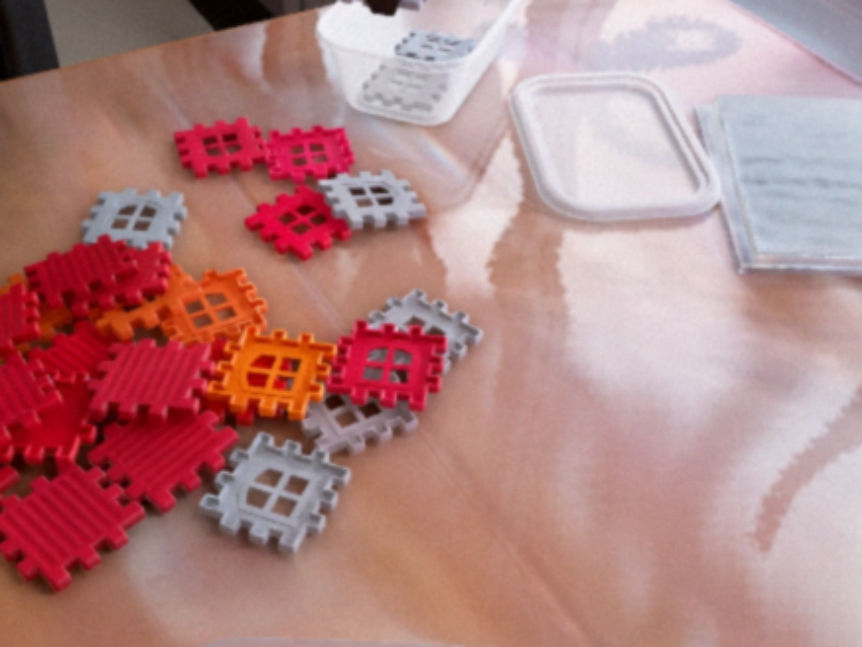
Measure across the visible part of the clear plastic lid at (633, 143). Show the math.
Actual span ≈ 11.2 cm
Edge pixels: (524, 149), (697, 140)
Apparent span = √((697 − 524)² + (149 − 140)²) = 173 px
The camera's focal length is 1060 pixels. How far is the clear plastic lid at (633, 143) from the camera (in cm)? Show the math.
Depth = focal length × actual span / apparent span = 1060 × 11.2 / 173 = 68.6 cm
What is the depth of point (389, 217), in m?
0.611
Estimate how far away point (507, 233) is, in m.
0.615
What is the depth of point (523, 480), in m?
0.481
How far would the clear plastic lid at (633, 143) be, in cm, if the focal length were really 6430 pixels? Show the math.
Depth = focal length × actual span / apparent span = 6430 × 11.2 / 173 = 416.3 cm
